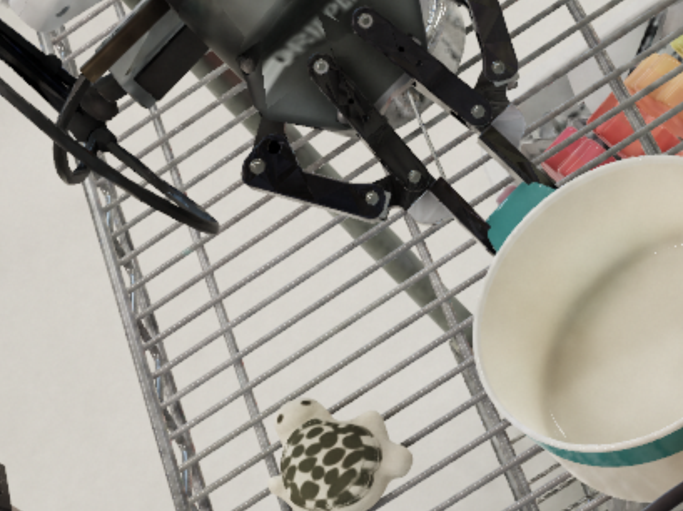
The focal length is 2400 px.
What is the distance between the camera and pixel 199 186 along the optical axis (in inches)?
90.58

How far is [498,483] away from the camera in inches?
75.88

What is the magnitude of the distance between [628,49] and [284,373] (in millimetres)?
538

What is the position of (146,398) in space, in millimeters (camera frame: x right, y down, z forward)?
(-92, 68, 1142)

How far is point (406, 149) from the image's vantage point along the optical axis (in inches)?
37.56

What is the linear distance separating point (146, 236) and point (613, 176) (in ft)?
4.586

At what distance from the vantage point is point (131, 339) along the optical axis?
116.8cm

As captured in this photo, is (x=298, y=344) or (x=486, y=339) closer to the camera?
(x=486, y=339)

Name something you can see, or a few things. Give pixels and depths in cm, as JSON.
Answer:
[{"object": "white bowl", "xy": [593, 343], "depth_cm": 96.6}, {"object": "white toy", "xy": [344, 476], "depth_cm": 102.7}]

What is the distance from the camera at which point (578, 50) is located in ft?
5.735

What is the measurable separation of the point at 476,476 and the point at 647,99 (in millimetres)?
471

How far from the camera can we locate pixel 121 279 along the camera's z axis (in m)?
1.197

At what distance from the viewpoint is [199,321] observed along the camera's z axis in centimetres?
220.3

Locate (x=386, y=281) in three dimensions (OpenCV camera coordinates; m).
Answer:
(0.040, 0.023, 2.108)

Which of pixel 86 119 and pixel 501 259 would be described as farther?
pixel 86 119

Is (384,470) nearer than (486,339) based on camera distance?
No

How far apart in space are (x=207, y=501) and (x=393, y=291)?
13.2cm

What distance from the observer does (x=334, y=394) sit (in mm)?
2069
